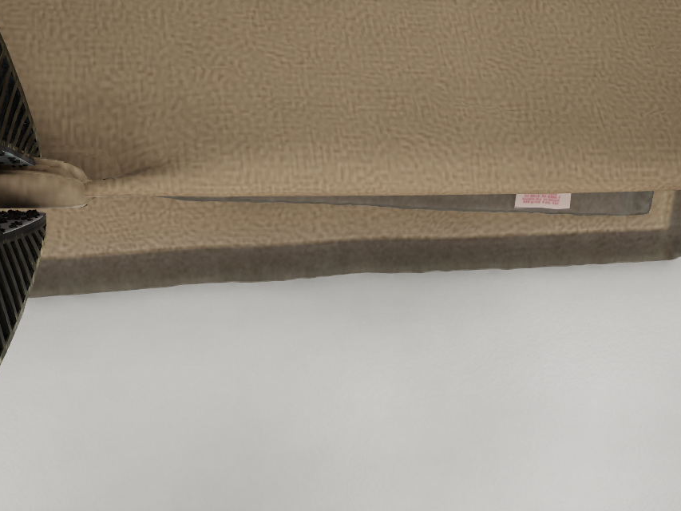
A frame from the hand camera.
| depth reading for the surface at column 406, row 36 (cm) | 24.2 |
| real distance the surface at column 601, row 454 to the surface at column 197, row 489 (cm) | 21.2 |
| the surface at column 138, row 272 camera range (cm) | 37.3 |
| measured depth of the surface at column 257, row 478 (cm) | 42.0 |
| camera depth of the surface at column 197, row 489 (cm) | 41.3 |
